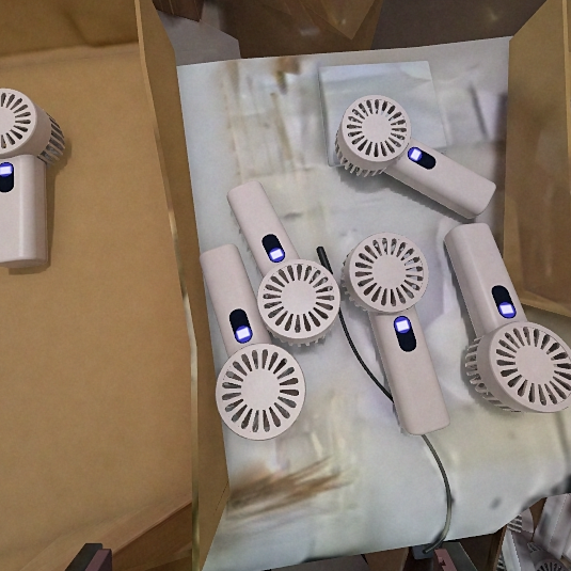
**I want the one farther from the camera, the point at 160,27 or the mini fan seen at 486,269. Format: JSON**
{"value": "point at 160,27"}

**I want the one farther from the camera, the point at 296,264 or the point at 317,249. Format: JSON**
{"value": "point at 317,249"}

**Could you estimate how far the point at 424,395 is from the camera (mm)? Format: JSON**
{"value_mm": 228}

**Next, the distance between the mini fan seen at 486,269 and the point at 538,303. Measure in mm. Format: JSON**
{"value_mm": 63}

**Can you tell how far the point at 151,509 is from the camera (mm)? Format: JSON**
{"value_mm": 230}

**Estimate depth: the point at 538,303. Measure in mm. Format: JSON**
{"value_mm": 262}

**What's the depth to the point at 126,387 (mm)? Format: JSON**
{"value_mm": 254}

